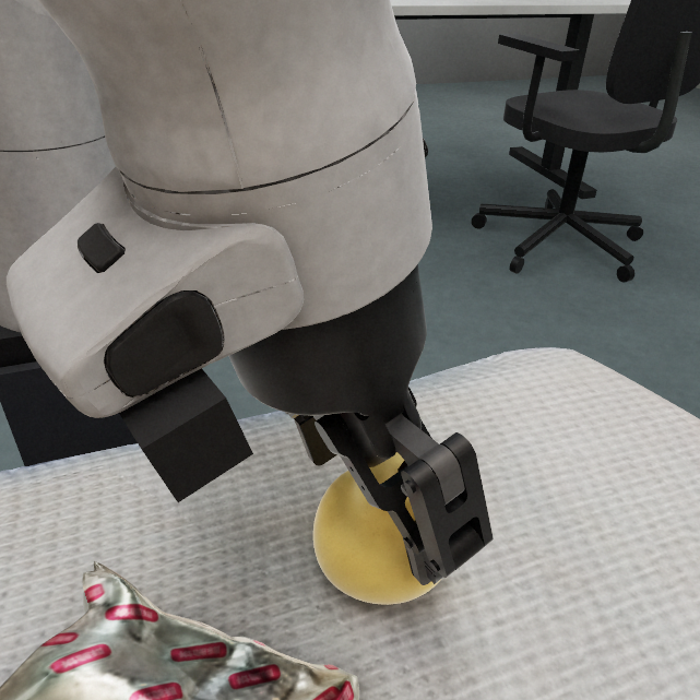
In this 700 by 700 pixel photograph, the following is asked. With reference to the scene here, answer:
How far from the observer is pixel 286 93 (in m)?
0.150

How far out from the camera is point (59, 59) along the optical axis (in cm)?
42.9

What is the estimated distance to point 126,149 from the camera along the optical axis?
0.167 metres

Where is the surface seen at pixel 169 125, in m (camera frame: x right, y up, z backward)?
(-0.041, 0.052, -0.155)

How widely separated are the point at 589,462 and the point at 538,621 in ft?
0.447

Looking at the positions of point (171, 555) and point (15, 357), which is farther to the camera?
point (15, 357)

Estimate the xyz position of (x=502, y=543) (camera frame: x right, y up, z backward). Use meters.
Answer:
(0.091, -0.115, -0.380)

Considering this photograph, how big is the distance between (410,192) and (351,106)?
35 millimetres

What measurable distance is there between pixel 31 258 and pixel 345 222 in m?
0.097

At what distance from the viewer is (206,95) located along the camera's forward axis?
14.8 cm

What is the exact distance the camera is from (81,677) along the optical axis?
26.7 centimetres

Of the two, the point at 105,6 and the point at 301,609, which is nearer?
the point at 105,6

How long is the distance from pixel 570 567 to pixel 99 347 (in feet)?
0.997

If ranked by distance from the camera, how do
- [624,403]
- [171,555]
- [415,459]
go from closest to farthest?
[415,459] < [171,555] < [624,403]

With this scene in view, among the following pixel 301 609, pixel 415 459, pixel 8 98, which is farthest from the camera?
pixel 8 98

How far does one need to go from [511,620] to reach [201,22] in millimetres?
313

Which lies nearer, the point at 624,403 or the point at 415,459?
the point at 415,459

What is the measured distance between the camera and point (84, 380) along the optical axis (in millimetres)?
165

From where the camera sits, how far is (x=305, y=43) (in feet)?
0.478

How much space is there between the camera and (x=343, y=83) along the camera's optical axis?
0.508 feet

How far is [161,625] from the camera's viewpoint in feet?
0.988

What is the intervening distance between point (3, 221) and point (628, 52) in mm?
1762

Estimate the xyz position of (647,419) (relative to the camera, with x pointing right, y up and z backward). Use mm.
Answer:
(221, -52, -477)
